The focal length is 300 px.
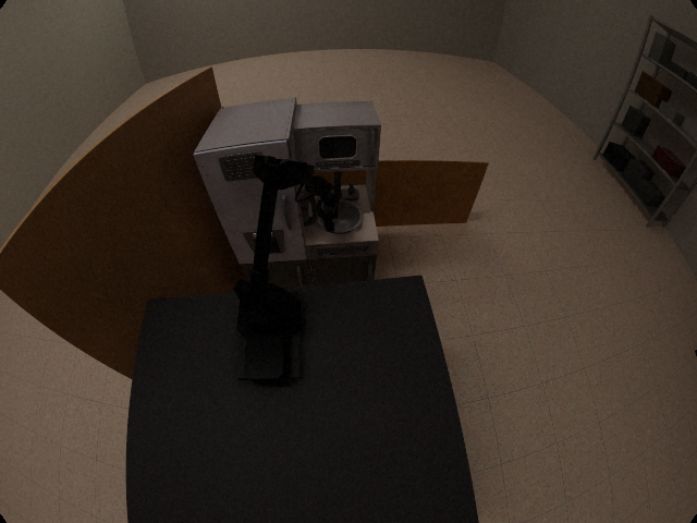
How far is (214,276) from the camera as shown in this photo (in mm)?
1095

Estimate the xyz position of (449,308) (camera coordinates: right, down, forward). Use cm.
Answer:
(48.0, 22.6, 134.6)

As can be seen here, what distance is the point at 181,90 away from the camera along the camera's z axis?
25.86 inches

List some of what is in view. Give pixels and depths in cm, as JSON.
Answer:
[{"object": "microwave door", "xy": [326, 155], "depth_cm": 85.7}]

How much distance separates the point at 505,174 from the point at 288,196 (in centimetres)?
190.4

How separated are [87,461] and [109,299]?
1.086 meters

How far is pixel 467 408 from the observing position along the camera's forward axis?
106.0cm

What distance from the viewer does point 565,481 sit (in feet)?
2.604

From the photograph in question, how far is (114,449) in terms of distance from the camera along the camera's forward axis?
868 millimetres

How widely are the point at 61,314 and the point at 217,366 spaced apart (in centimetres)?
41.9

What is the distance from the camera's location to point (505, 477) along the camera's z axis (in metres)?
0.859

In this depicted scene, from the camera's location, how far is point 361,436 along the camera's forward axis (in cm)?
51.8

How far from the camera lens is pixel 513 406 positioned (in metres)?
1.043

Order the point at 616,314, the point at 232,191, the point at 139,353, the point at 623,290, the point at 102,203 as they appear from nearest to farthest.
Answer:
the point at 102,203 → the point at 139,353 → the point at 232,191 → the point at 616,314 → the point at 623,290

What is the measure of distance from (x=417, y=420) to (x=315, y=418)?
208 millimetres

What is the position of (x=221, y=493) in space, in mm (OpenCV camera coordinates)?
(-255, 465, 429)

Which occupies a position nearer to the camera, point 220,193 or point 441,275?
point 220,193

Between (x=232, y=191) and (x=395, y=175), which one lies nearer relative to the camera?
(x=232, y=191)
